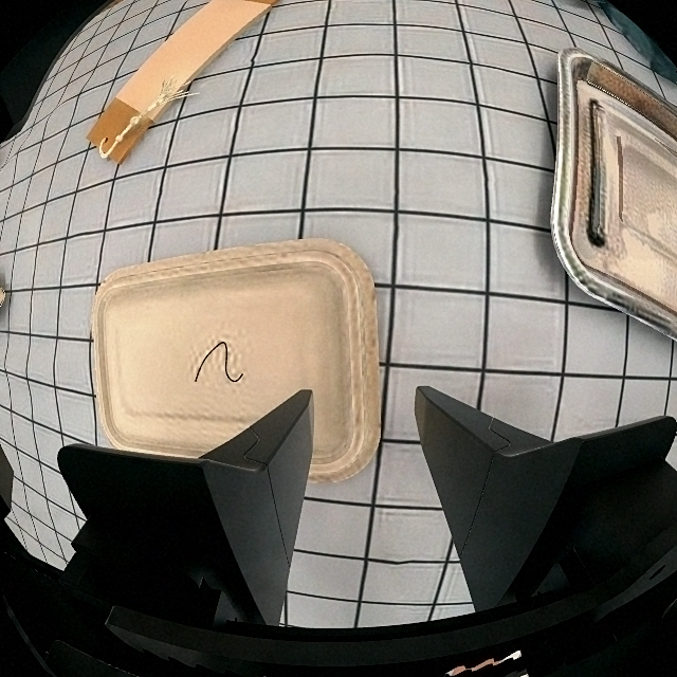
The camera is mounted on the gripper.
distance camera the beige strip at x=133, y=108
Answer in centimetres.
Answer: About 17.2 cm
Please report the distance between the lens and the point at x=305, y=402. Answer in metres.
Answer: About 0.094 m
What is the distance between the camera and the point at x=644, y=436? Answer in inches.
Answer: About 1.4 in
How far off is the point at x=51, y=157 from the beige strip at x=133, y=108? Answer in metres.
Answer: About 0.113 m
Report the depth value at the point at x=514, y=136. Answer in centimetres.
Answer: About 14.7 cm
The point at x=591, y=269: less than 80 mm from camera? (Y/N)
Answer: N
